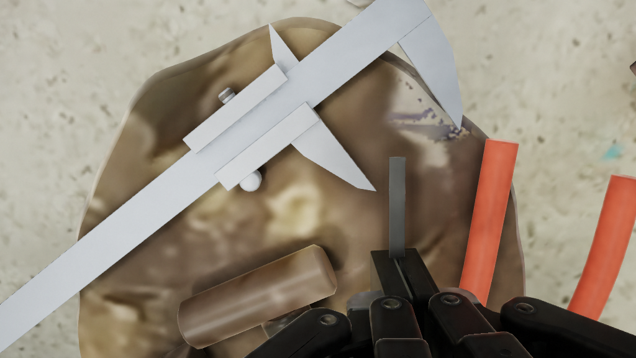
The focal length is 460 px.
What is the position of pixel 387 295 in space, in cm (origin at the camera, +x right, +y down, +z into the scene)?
(2.0, 3.4, 13.4)

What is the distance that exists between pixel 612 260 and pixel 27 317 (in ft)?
0.788

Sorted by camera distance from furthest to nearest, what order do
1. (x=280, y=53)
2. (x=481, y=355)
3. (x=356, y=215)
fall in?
1. (x=356, y=215)
2. (x=280, y=53)
3. (x=481, y=355)

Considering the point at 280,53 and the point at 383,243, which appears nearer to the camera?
the point at 280,53

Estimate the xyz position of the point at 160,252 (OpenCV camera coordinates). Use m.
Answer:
(-0.065, 0.030, 0.190)

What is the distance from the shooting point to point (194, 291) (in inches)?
7.70

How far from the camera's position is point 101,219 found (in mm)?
186

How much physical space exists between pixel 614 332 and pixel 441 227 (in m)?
0.082

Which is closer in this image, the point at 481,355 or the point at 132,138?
the point at 481,355

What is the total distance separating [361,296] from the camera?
144 mm

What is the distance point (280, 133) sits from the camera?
0.170 m

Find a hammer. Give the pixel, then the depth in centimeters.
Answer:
(289, 286), 17.3 centimeters

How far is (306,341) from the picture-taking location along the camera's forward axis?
115mm

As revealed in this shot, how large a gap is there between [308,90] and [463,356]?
0.102m

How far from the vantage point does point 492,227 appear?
17.7 centimetres

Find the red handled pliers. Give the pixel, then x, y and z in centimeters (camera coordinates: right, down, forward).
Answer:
[504, 156], at (6.8, -0.8, 16.9)

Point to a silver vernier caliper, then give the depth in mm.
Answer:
(290,94), 168 mm

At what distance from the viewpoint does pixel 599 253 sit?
0.604 feet

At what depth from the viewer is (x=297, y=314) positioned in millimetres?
179

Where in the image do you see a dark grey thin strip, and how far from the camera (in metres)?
(394,193), 0.159 metres
